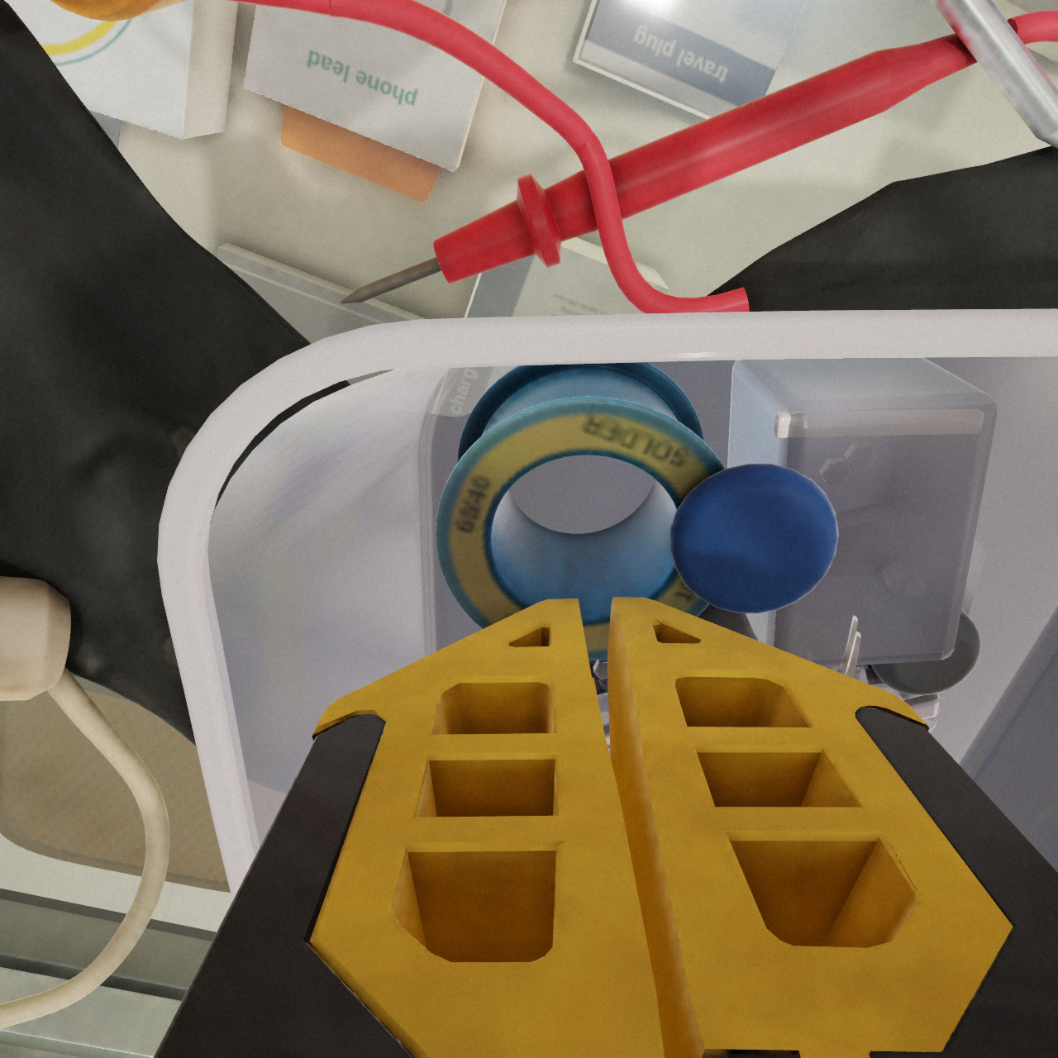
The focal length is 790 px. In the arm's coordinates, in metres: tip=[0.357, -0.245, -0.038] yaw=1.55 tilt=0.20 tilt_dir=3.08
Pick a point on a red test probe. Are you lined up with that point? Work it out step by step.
Red test probe: pixel (655, 182)
Going straight down, the gripper lands at: (576, 496)
Error right in the image ≈ 0.009 m
Error up in the image ≈ 0.048 m
Image right, in the arm's axes = (cos(yaw), sin(yaw)) = (cos(1.55), sin(1.55)) = (0.021, 1.000)
Image up, in the arm's axes = (-sin(yaw), cos(yaw)) = (-1.000, 0.021)
Move = error right * image right + error up * image up = 0.009 * (0.021, 1.000) + 0.048 * (-1.000, 0.021) = (-0.048, 0.010) m
Target = tip + move = (0.357, -0.245) + (-0.048, 0.010) = (0.309, -0.235) m
Length of the move = sqrt((-0.048)^2 + 0.010^2) = 0.049 m
Lined up (within 0.02 m)? 0.049 >= 0.02, so no
